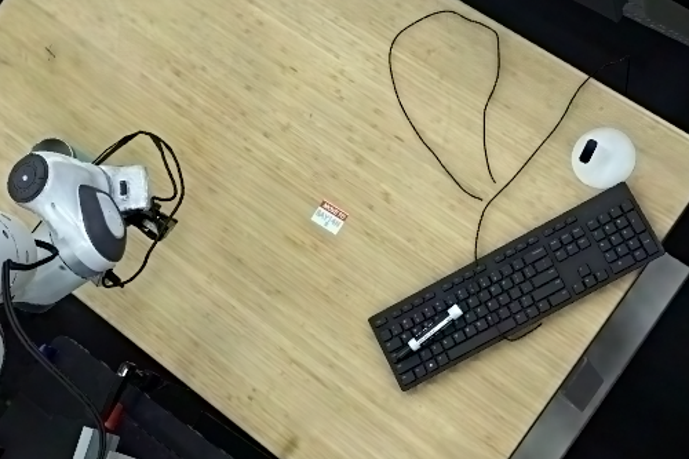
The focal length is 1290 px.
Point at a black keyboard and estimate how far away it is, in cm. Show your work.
Position in the image: (511, 298)
Edge pixels: (386, 357), (647, 219)
Apparent span = √((647 − 386)² + (357 − 219)²) = 295 px
Real span ≈ 44.2 cm
Distance = focal length × real span ÷ apparent span = 1290 × 44.2 ÷ 295 = 193.3 cm
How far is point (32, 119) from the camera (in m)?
2.27
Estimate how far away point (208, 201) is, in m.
2.14
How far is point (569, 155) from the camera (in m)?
1.99
